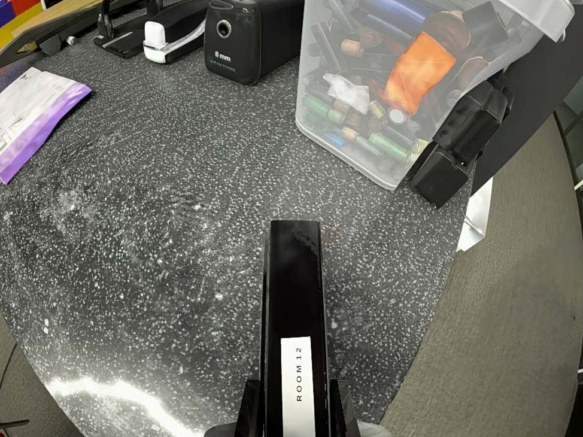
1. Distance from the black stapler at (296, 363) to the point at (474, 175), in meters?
0.526 m
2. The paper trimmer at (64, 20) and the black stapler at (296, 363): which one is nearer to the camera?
the black stapler
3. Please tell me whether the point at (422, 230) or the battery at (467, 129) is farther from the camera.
the point at (422, 230)
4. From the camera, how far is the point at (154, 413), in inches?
5.6 in
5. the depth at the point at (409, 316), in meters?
0.203 m
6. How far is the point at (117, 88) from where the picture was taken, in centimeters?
29.2 cm
